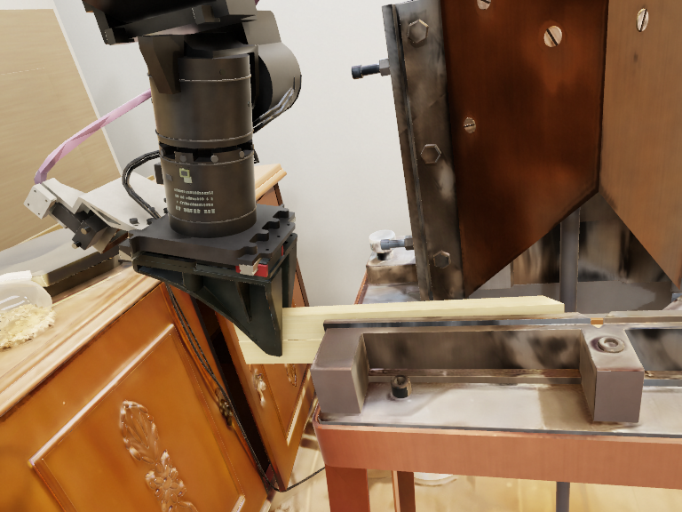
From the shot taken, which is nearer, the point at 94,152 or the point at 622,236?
the point at 622,236

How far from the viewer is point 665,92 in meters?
0.249

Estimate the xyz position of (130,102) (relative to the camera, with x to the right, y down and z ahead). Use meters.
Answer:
(-0.171, -0.124, 0.375)

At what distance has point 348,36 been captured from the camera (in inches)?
58.17

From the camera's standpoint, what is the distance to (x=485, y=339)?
0.941ft

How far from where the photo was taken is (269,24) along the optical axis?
12.92 inches

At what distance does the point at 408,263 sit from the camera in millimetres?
418

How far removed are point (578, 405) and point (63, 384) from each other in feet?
2.292

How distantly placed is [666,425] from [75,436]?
75.8cm

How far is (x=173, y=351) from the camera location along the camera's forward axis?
2.963 feet

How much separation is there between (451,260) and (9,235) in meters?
1.145

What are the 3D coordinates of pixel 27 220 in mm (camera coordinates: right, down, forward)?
(-777, -87, 1146)

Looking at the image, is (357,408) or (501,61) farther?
(357,408)

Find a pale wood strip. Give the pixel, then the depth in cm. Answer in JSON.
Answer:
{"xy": [310, 321], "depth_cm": 32.7}

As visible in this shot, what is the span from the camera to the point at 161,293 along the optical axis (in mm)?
875

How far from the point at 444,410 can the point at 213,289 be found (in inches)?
6.86

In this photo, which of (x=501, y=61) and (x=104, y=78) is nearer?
(x=501, y=61)

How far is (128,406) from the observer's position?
791 mm
